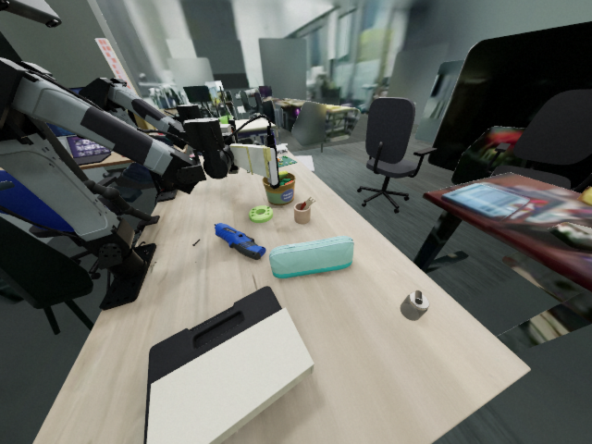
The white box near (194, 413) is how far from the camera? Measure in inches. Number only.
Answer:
7.7
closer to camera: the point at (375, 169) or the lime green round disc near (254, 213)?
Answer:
lime green round disc near (254, 213)
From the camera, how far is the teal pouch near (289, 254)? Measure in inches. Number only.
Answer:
16.2
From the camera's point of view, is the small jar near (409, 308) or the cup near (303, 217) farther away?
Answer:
cup
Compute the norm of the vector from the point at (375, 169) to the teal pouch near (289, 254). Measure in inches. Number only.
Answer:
71.2
